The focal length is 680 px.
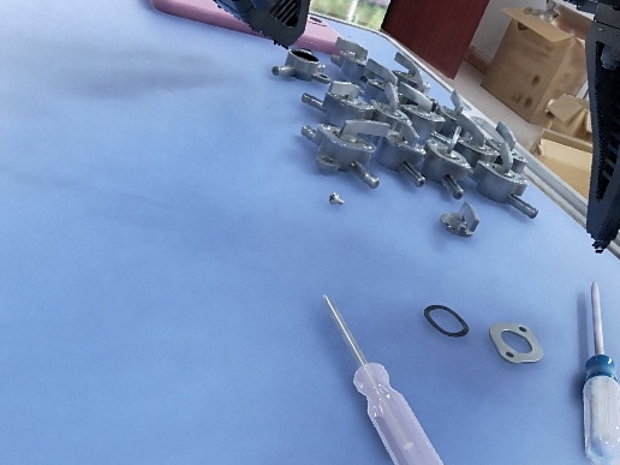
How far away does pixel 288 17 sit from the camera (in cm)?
38.1

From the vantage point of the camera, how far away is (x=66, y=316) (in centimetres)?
18.4

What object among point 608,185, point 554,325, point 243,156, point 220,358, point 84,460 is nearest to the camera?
point 84,460

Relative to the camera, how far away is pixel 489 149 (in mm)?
404

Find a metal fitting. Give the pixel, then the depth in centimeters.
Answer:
(331, 143), 33.1 centimeters

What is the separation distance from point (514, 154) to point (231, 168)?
7.80 inches

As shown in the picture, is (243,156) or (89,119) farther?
(243,156)

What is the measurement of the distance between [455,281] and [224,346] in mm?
120

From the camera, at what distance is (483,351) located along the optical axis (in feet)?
0.782

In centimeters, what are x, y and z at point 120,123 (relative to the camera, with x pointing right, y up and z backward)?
(-8.2, 4.7, -30.0)

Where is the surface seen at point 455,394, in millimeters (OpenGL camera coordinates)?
(47, -52, -211)

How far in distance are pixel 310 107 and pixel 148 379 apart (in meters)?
0.262

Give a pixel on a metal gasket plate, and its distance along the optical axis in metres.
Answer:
(501, 351), 0.239 metres

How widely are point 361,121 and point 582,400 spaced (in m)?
0.168

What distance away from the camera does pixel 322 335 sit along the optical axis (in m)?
0.215

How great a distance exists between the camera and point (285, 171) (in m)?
0.316

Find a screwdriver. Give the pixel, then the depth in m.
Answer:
(596, 407), 0.213 m

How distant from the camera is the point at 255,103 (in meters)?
0.380

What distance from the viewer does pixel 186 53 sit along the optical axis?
415mm

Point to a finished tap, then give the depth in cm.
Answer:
[437,170], 36.4 cm
